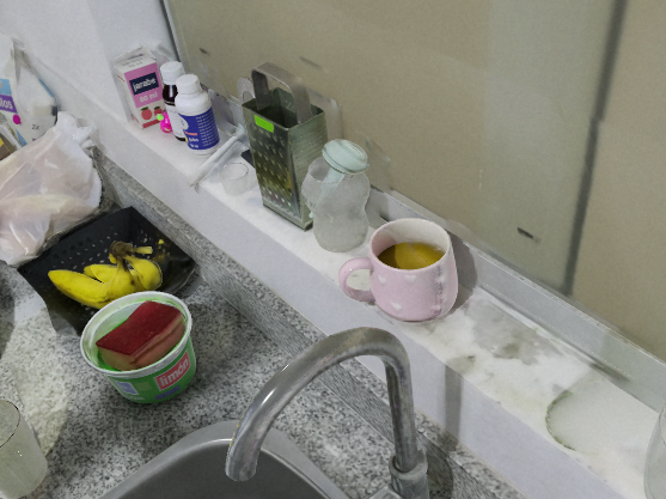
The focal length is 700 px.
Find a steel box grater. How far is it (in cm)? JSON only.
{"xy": [276, 160], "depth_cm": 84.2}
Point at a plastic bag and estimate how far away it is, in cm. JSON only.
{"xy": [11, 230], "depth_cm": 109.9}
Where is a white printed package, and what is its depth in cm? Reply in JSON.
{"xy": [31, 108], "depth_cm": 127.3}
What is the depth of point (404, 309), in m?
0.746
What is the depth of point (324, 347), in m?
0.538
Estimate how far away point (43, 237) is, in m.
1.122
